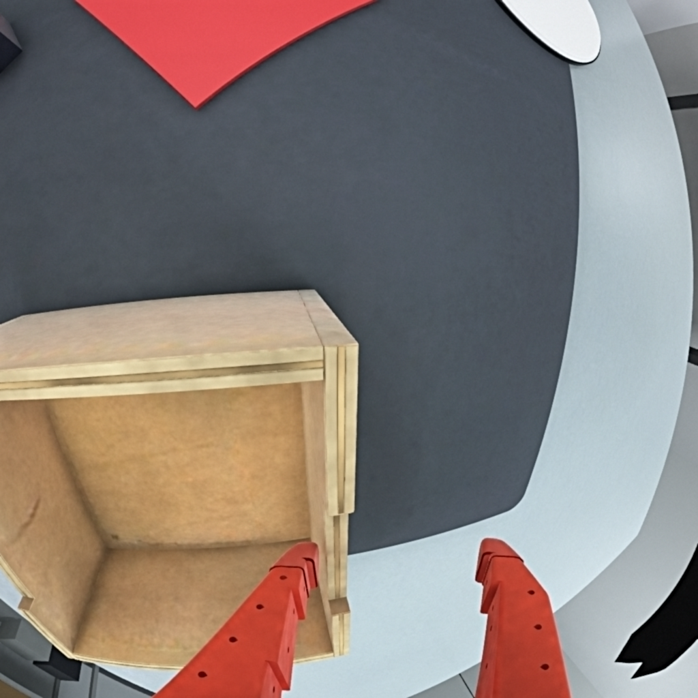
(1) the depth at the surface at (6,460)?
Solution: 6.8 centimetres.
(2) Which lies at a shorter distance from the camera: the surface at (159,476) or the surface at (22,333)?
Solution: The surface at (22,333).
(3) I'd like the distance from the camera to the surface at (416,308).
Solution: 13.5 centimetres.
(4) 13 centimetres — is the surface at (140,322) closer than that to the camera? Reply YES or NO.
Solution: YES.
